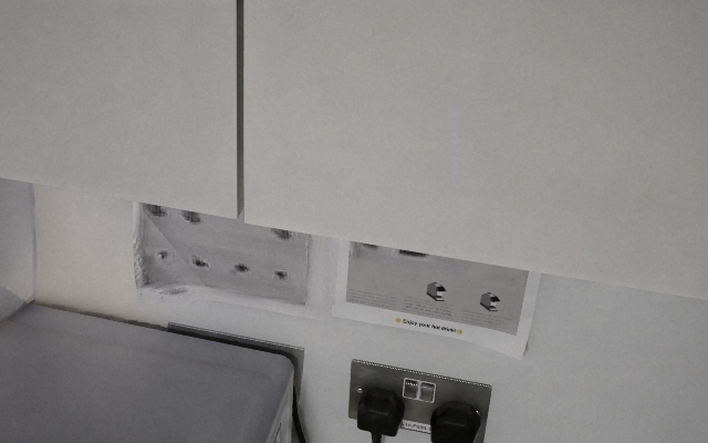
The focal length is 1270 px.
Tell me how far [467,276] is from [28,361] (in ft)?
1.435

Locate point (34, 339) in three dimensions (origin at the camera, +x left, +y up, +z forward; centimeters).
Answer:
(31.9, -11.8, 126.9)

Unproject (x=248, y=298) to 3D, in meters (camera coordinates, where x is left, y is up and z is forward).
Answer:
(0.105, -0.077, 1.266)

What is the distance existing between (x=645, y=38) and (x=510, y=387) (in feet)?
2.077

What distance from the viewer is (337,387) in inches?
51.84

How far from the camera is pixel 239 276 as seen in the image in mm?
1250

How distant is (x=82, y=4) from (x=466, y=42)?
23.0cm

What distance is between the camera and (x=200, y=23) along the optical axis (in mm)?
744

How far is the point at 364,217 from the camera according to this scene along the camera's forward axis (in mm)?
804

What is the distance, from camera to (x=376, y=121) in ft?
2.485

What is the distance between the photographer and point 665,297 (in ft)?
3.793

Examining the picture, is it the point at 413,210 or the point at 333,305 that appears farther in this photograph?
the point at 333,305

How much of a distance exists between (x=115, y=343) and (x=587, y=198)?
65.4 cm

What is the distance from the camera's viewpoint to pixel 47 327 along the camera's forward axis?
1.290m

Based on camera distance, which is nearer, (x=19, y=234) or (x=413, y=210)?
(x=413, y=210)

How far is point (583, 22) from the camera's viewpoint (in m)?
0.691

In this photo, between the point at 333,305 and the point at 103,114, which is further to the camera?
the point at 333,305

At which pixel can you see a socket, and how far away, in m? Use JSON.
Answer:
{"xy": [385, 380], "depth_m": 1.292}
